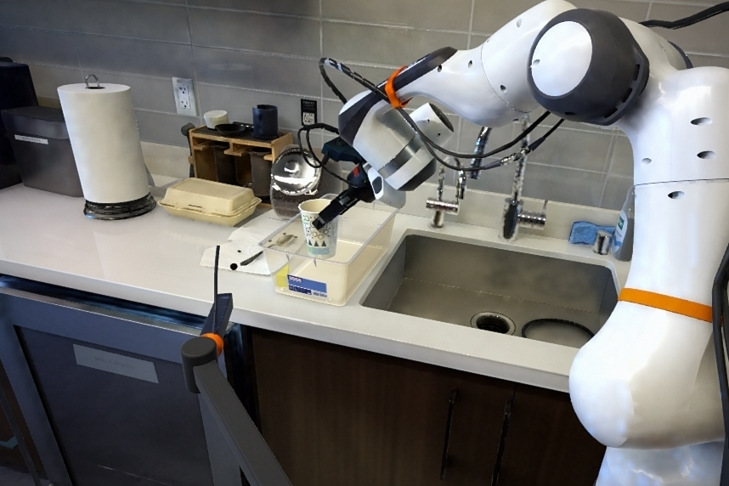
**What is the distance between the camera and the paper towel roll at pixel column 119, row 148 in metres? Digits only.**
1.20

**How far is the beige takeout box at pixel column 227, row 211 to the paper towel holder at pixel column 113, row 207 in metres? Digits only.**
0.30

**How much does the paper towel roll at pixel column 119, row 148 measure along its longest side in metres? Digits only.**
0.30

